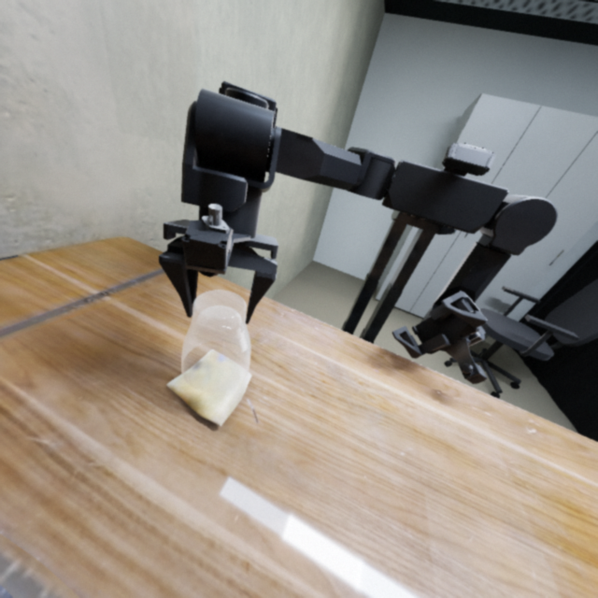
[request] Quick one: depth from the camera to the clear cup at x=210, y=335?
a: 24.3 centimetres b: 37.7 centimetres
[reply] a: 24.3 centimetres
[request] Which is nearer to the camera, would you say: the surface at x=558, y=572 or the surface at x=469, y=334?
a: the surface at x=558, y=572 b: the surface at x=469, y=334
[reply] a: the surface at x=558, y=572
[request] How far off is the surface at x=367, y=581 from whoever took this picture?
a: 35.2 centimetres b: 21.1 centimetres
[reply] b: 21.1 centimetres
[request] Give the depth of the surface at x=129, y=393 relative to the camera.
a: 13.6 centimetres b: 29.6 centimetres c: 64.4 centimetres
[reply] b: 29.6 centimetres
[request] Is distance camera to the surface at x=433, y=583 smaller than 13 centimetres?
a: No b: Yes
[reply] a: No
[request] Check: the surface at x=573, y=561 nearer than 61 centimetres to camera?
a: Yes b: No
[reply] a: Yes
